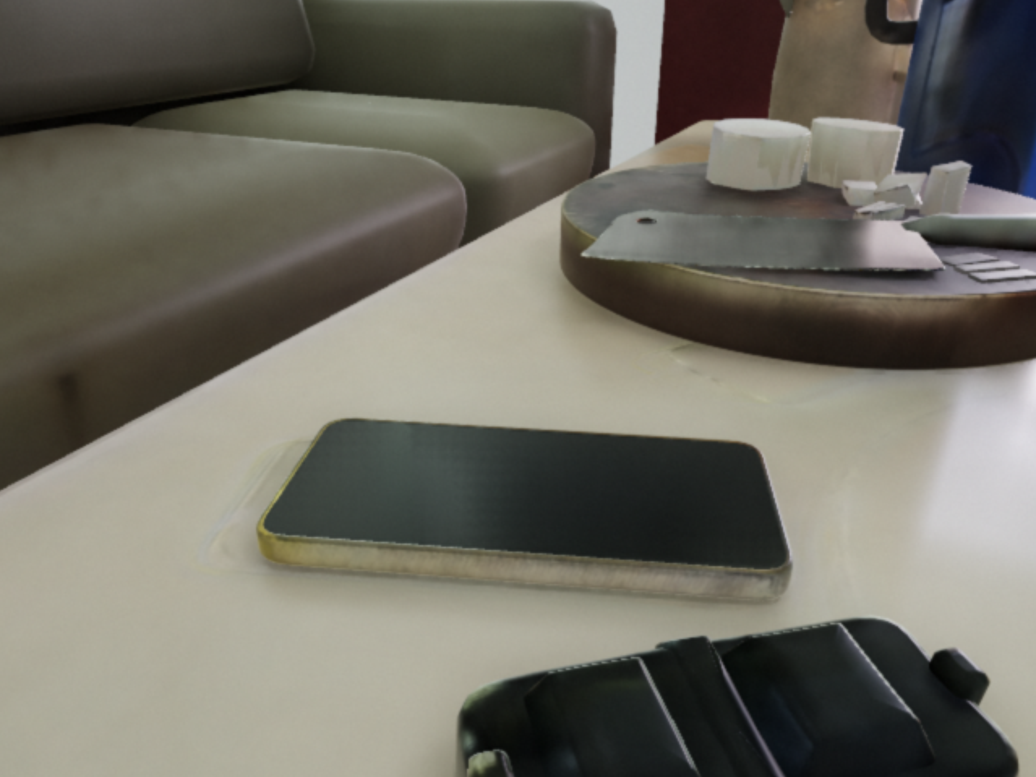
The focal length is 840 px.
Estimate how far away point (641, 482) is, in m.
0.285
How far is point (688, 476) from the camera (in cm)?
28.9
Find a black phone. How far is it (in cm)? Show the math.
Location: (500, 487)
Edge pixels: (282, 485), (782, 523)
Span in the image = √((782 - 282)² + (523 - 485)²) = 501 px
True span ≈ 16.3 cm
Distance = focal length · true span / span in the image = 840 · 16.3 / 501 = 27.3 cm
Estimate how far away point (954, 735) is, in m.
0.175
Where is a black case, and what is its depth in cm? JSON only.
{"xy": [730, 756], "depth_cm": 17.0}
